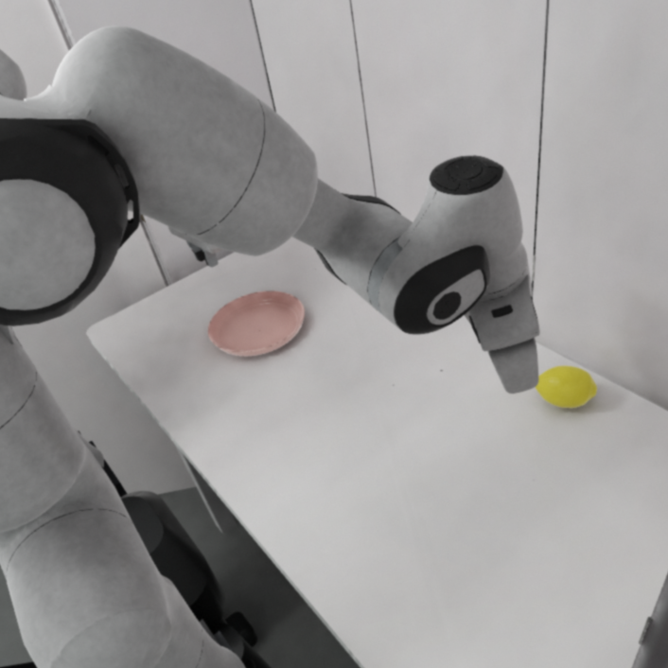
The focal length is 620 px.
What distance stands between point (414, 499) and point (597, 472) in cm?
26.0

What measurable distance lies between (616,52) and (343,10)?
0.52 m

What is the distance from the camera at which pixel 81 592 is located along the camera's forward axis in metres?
0.45

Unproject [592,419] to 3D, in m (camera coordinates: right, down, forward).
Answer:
(0.396, 0.132, 0.930)

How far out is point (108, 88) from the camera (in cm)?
36.3

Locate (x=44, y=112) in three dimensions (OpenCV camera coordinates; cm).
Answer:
(-15.8, -12.1, 35.1)

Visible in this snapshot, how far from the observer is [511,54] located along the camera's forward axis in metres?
0.86

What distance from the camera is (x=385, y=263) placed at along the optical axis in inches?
23.99

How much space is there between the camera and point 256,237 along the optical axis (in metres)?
0.45

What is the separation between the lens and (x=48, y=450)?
0.43 metres

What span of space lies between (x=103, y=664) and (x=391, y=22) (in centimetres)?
96.3

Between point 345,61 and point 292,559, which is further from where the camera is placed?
point 345,61

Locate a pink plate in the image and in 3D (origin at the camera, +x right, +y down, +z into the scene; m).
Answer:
[261, 325], at (-0.145, -0.016, 1.254)

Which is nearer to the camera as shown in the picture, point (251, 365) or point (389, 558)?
point (389, 558)

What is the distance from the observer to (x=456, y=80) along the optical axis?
3.143 feet

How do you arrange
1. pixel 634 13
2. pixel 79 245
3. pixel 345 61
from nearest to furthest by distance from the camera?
pixel 79 245
pixel 634 13
pixel 345 61

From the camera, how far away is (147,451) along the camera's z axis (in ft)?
5.94

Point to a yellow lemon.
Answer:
(576,388)

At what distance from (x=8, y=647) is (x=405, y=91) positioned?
167.2 centimetres
